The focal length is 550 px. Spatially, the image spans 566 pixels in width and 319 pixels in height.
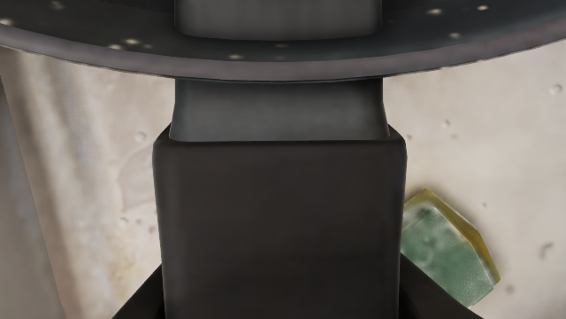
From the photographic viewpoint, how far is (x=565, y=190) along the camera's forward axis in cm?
33.8

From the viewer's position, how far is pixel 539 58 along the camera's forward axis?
0.322m

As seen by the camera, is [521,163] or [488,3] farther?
[521,163]

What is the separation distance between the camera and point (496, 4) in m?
0.085

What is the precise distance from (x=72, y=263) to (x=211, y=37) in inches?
10.81

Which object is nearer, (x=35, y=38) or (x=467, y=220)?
(x=35, y=38)

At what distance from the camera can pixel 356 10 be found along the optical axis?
8.3cm

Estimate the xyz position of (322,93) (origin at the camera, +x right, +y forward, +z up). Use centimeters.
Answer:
(0.6, 8.4, 1.0)

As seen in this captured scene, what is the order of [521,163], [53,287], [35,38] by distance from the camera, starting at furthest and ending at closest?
1. [521,163]
2. [53,287]
3. [35,38]

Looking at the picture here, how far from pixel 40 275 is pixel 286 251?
0.850 ft

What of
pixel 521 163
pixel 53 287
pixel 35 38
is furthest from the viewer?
pixel 521 163

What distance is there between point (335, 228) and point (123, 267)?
28.4 cm

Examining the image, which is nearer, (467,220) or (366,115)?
(366,115)

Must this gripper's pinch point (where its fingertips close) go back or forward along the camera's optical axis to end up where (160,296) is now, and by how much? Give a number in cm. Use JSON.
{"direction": "back", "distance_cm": 2.8}

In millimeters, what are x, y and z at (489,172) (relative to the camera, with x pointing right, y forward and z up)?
(126, 338, -8)

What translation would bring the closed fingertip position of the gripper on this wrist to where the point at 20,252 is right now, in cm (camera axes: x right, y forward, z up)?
(-13.5, 16.9, -2.6)

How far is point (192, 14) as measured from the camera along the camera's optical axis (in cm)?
8.2

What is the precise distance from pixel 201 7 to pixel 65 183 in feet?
0.858

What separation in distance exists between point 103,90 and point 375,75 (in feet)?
0.885

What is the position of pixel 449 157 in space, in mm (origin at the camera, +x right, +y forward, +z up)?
(101, 336, 1)

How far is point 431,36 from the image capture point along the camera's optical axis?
0.080 metres

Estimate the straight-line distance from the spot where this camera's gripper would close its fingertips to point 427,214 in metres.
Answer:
0.218

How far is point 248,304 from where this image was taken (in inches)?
3.15

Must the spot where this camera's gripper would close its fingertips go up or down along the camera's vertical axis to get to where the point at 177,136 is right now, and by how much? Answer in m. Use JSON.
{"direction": "up", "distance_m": 0.026}

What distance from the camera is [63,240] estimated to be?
316mm

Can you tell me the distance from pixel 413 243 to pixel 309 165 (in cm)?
25.0

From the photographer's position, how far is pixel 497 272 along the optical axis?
1.105ft
